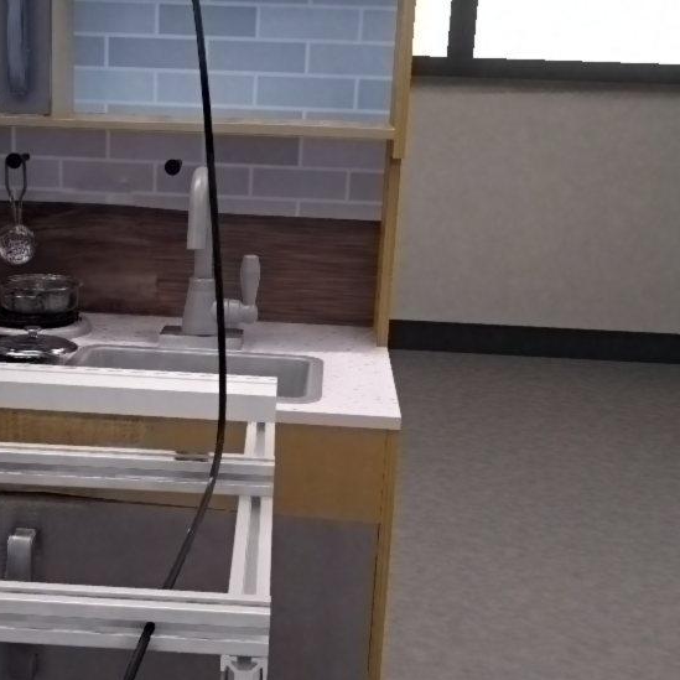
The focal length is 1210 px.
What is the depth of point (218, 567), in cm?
115.8
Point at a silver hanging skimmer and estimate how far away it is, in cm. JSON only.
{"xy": [8, 228], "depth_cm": 142.1}
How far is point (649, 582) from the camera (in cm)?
227.9
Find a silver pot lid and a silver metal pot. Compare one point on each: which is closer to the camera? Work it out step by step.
Silver pot lid: at (8, 344), depth ≈ 120.7 cm
Silver metal pot: at (20, 292), depth ≈ 137.3 cm
Depths: 120.7 < 137.3
Closer: silver pot lid
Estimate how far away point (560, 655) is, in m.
1.99
